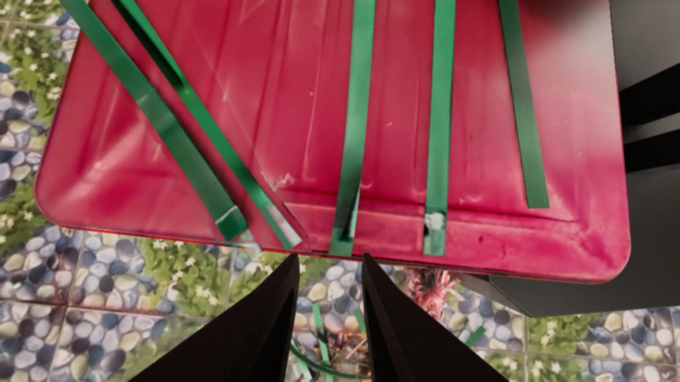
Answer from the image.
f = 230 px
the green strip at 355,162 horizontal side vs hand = right
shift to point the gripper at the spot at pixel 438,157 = right by 0.076 m and up by 0.026 m
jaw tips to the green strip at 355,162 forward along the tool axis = 0.074 m
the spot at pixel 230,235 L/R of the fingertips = left
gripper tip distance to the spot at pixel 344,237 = 0.048 m
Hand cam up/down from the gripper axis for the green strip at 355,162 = up
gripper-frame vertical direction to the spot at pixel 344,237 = down
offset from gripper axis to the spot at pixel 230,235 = left by 0.068 m and down by 0.015 m
